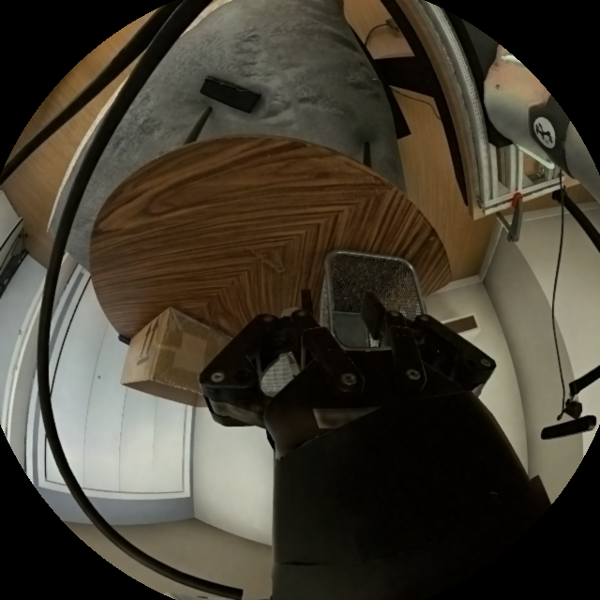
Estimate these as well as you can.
The distance between the lens and the spot at pixel (181, 228) is 178 mm.
As the crow flies, the black rectangular block at (248, 97) to the grey mesh penholder at (348, 323) is 543 mm.
From the spot at pixel (417, 94) to the spot at pixel (226, 280) it is 1166 mm.
When the grey mesh penholder at (348, 323) and the black rectangular block at (248, 97) are compared by distance to the camera, the closer is the grey mesh penholder.
Judging by eye, the spot at pixel (122, 157) is 450 mm from the camera.
